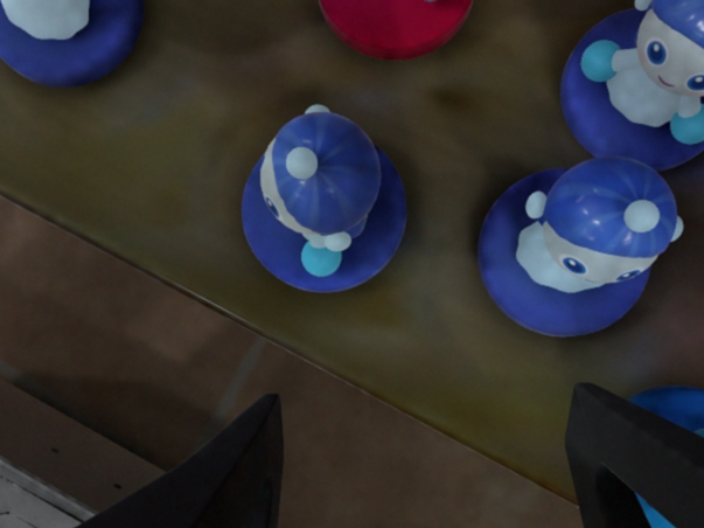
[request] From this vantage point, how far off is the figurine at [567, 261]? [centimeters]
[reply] 13.1 centimeters.
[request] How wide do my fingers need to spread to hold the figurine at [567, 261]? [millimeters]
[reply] 44 millimeters.
